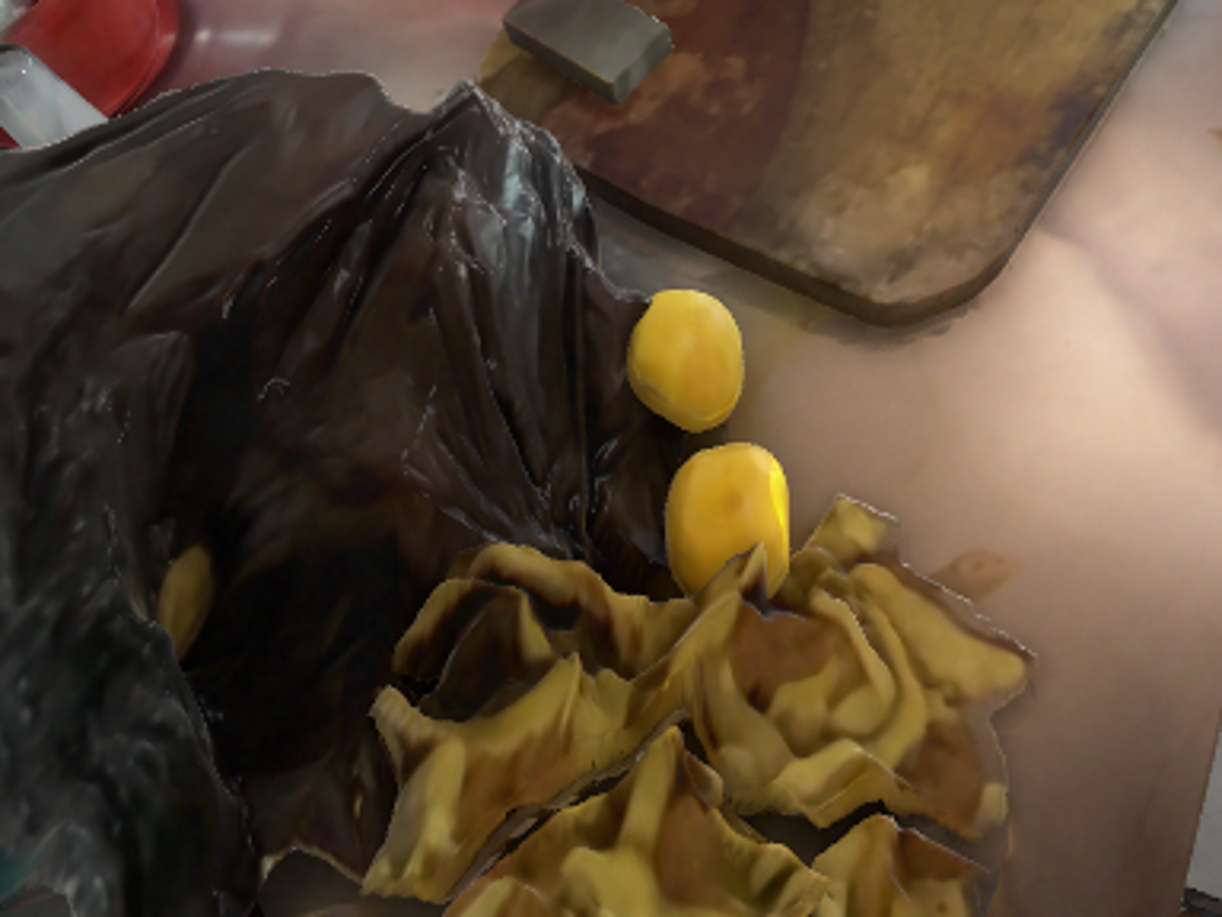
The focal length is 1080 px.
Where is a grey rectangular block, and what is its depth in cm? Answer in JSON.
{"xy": [612, 52], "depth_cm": 54.7}
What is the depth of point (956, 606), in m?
0.446
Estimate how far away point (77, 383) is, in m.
0.424
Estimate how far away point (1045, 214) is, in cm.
52.0
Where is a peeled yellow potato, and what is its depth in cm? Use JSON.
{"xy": [688, 348], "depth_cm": 46.5}
